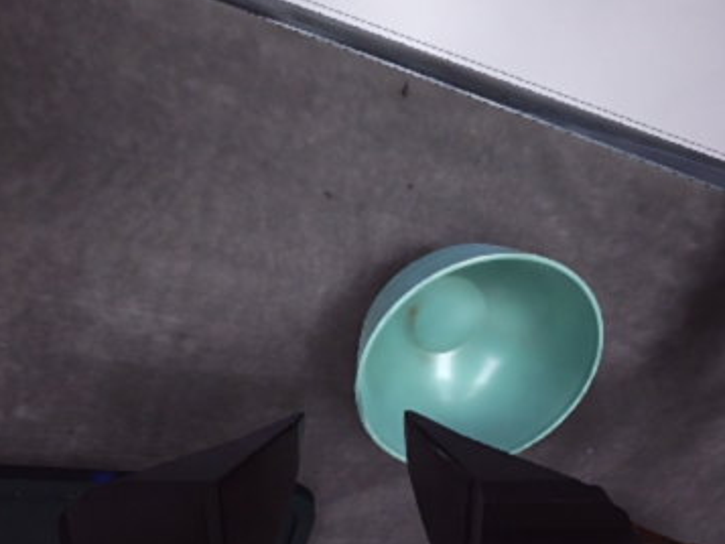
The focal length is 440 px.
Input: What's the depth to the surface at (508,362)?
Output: approximately 25.4 centimeters
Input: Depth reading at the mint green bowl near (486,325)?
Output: approximately 25.7 centimeters
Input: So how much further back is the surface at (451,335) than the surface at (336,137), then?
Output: approximately 5.2 centimeters
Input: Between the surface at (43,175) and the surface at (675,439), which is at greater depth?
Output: the surface at (675,439)
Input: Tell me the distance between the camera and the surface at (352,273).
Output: approximately 23.6 centimeters
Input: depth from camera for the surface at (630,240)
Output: approximately 26.0 centimeters
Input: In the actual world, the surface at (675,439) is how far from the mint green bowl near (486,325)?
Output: approximately 22.7 centimeters
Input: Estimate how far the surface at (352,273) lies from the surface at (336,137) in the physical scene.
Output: approximately 7.1 centimeters
